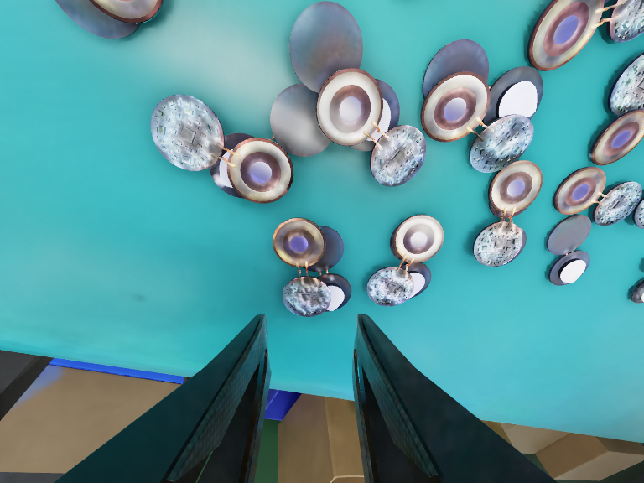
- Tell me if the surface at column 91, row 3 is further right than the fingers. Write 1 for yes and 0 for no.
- 0
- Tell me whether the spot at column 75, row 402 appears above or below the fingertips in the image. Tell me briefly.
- The spot at column 75, row 402 appears below the fingertips in the image.
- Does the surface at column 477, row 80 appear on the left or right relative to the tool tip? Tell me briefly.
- Going by the photo, right.
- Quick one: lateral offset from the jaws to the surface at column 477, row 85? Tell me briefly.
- From here, 2.4 in to the right.
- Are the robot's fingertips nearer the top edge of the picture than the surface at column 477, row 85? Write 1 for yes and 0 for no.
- 0.
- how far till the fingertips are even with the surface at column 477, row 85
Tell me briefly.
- Roughly 1.4 in ahead of the tips.
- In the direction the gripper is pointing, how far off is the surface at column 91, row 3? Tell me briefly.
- Still 1.0 in.
